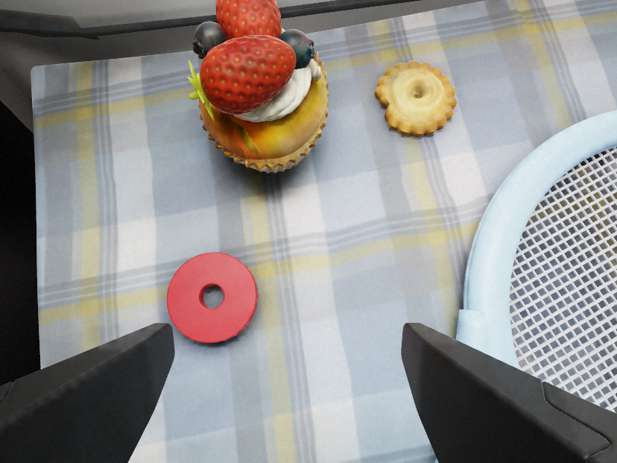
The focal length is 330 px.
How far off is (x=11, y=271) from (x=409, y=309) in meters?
0.681

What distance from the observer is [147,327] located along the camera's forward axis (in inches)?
3.15

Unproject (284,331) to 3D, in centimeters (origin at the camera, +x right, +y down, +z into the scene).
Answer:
(-1.2, 5.0, 16.4)

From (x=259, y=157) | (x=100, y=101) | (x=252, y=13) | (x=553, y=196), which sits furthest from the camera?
(x=100, y=101)

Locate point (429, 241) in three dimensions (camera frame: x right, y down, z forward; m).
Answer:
(0.064, 0.006, 0.177)

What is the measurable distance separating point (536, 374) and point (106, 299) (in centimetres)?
21.0

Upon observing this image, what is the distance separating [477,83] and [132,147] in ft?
0.663

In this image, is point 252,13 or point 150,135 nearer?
point 252,13

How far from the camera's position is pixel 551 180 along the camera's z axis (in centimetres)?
16.7

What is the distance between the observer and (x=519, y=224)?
6.31 inches

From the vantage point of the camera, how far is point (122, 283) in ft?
0.551

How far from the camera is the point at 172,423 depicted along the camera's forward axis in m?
0.153

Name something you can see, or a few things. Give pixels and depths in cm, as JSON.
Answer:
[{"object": "strawberry cupcake", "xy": [273, 80], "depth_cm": 12.4}, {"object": "blue racket", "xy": [488, 275], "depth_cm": 15.4}, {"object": "small tan cookie", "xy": [419, 110], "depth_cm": 18.4}, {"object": "red disc", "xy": [186, 297], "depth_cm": 15.9}]

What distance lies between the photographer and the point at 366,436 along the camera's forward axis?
6.05 inches

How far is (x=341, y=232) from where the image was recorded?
177 mm

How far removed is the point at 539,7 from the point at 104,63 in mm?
267

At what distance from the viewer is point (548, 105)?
0.647ft

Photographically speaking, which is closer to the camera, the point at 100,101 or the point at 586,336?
the point at 586,336
